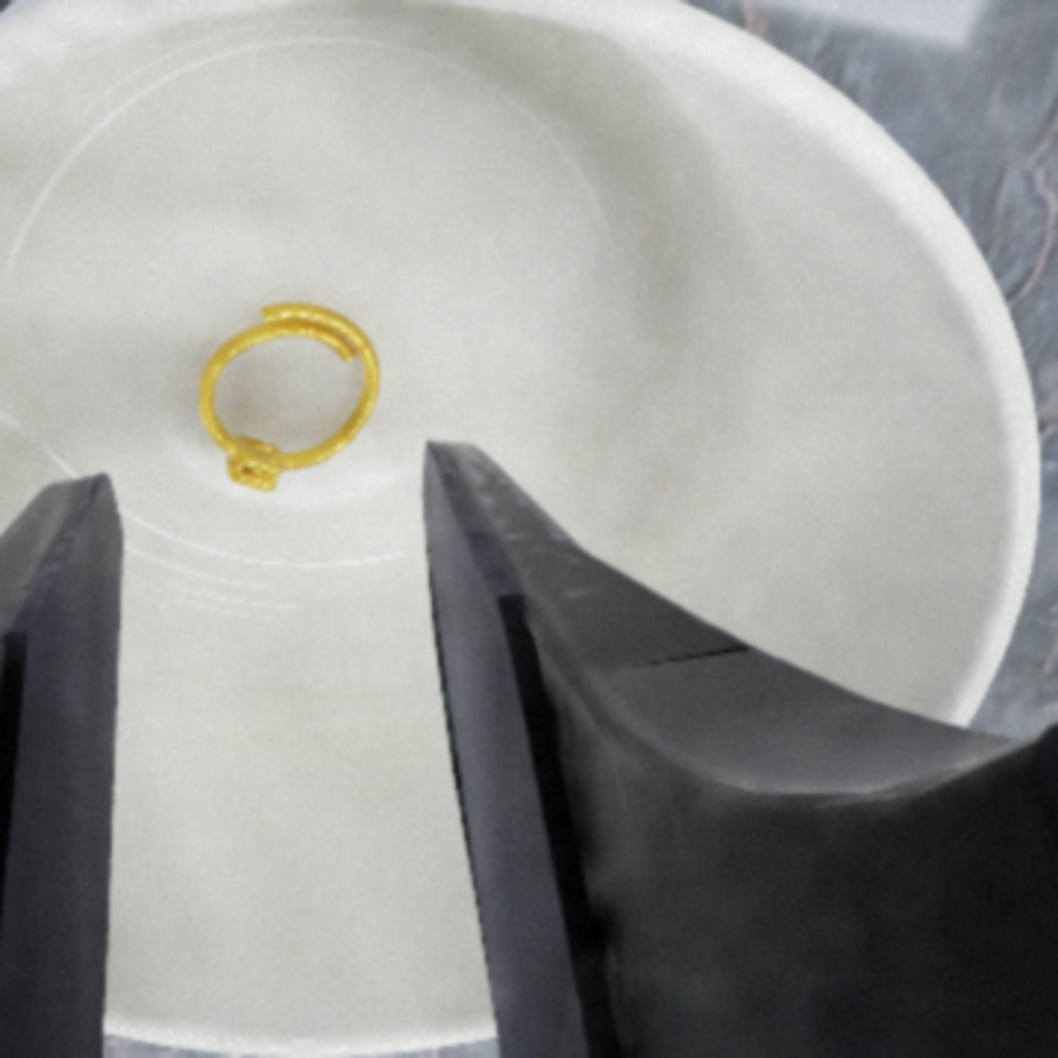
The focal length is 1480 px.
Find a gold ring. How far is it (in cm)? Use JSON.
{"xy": [265, 459], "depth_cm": 18.0}
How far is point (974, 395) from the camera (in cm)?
11.7
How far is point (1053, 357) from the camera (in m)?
0.190
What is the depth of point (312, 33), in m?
0.153
